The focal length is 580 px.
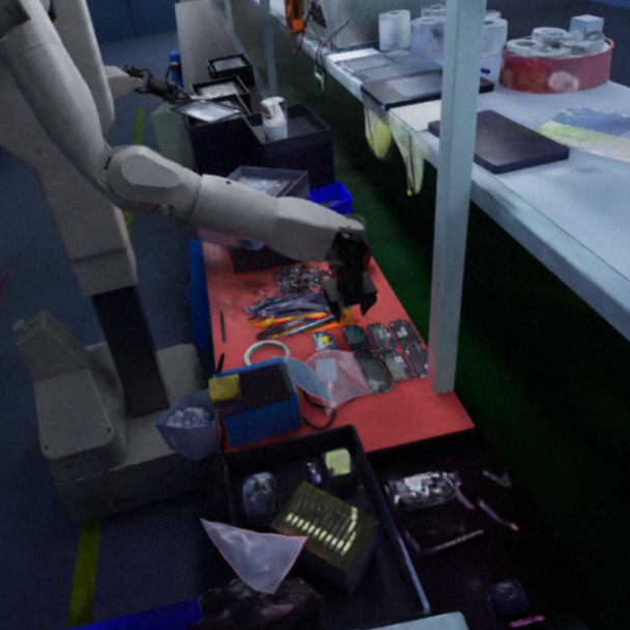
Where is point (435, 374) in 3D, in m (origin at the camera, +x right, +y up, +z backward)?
(0.220, -0.104, -1.152)

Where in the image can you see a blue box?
(276, 413)

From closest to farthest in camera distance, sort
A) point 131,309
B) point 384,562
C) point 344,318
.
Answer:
point 384,562
point 344,318
point 131,309

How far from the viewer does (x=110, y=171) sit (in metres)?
0.992

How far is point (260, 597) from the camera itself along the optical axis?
731 mm

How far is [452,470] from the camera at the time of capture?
104.0cm

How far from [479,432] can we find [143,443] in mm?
1102

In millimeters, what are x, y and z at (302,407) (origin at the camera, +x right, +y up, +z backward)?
(-34, -174, -1178)

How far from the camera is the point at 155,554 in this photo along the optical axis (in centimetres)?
177.0

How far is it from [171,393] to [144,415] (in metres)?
0.116

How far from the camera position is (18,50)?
0.948 m

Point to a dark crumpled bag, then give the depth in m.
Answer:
(291,604), 0.731 m

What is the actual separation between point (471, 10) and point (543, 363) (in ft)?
2.357

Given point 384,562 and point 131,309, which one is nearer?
point 384,562

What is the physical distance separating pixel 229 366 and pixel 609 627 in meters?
0.774

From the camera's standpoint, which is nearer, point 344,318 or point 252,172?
point 344,318

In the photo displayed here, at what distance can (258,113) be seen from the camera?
191.9cm

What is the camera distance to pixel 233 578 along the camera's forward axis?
1.704 meters

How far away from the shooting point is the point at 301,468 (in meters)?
0.966
